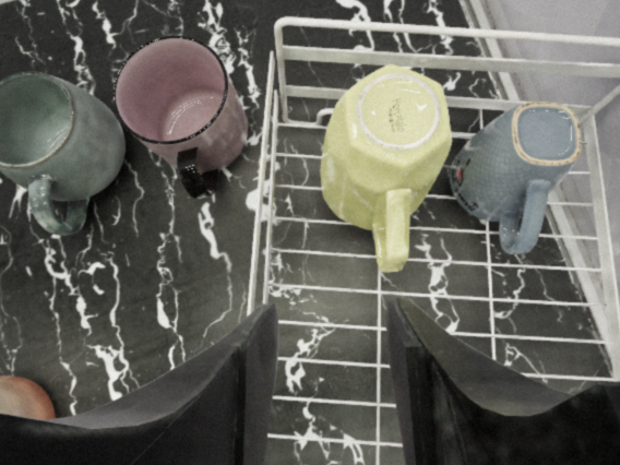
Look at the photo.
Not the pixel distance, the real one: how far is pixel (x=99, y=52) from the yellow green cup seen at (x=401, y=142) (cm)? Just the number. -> 35.9
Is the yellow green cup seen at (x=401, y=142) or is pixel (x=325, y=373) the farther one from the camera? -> pixel (x=325, y=373)
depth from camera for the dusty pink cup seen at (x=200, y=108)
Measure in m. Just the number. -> 0.425
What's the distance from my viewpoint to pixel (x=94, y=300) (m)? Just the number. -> 0.407
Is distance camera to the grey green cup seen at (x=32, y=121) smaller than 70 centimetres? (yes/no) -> yes
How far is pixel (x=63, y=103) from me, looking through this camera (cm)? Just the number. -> 41.6
